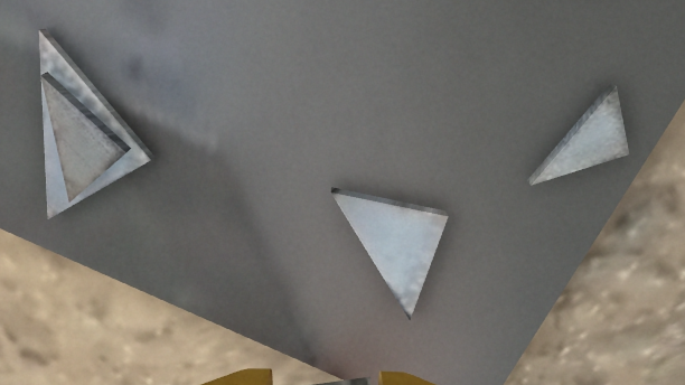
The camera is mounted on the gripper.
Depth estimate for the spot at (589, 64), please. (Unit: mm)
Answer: Roughly 114 millimetres from the viewpoint.
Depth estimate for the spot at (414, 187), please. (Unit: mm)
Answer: Roughly 128 millimetres from the viewpoint.
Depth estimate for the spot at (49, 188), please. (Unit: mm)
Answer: Roughly 124 millimetres from the viewpoint.
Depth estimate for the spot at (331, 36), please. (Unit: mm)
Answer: Roughly 113 millimetres from the viewpoint.
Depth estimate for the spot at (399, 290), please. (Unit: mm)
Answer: Roughly 137 millimetres from the viewpoint.
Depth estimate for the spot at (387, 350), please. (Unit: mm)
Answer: Roughly 150 millimetres from the viewpoint.
